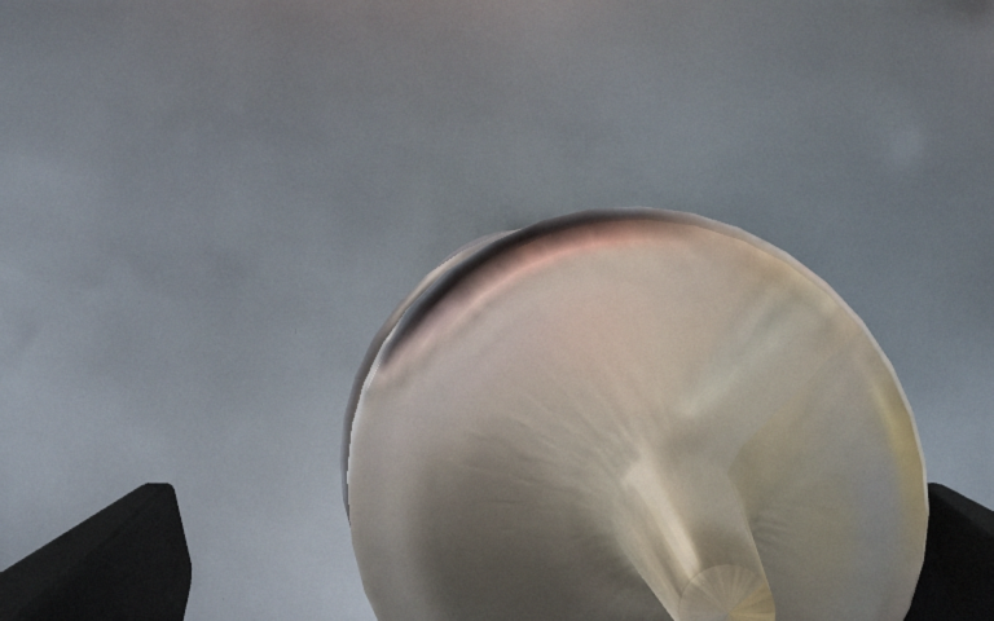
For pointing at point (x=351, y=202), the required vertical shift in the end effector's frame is down.
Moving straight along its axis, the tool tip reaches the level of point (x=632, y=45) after 15 centimetres.
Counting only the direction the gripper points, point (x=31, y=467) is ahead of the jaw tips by 11 centimetres.
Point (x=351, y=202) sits 14 centimetres from the gripper's fingertips.
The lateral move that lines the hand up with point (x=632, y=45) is 3 centimetres to the right.
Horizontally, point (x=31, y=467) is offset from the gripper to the left.
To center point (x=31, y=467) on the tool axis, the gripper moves 12 centimetres to the left and 8 centimetres down.
